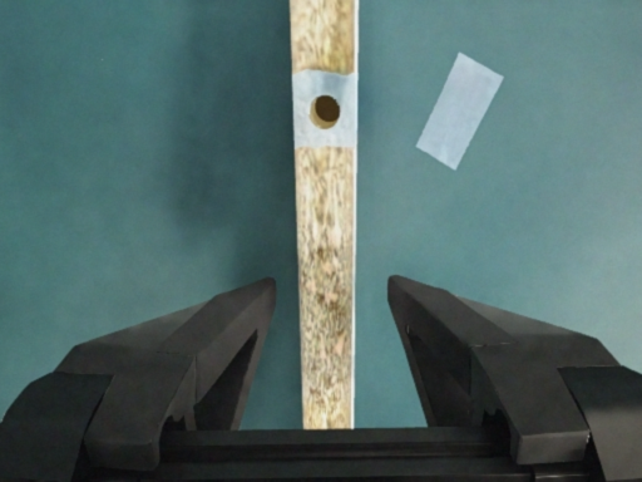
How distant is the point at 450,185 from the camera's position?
17.7cm

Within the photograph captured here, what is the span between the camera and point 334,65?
11.7cm

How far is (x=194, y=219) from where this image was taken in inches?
7.48

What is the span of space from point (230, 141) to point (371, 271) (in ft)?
0.245

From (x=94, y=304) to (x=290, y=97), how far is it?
12.3cm

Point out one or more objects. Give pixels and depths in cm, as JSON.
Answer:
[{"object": "wooden board", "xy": [317, 133], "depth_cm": 12.3}]

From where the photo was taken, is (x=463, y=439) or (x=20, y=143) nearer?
(x=463, y=439)

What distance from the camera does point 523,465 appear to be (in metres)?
0.079

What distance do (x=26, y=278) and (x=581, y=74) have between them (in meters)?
0.231

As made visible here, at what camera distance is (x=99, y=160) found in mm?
185

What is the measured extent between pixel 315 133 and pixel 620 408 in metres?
0.087

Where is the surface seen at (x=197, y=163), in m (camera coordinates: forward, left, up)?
(0.182, 0.047, 0.029)

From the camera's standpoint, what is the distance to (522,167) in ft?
0.566

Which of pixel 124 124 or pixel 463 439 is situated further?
pixel 124 124

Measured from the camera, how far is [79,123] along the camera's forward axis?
0.593ft

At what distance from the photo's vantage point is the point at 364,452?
0.085 metres

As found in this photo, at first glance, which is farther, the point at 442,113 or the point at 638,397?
the point at 442,113

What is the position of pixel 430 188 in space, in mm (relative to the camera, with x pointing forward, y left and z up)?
(178, -41, 19)
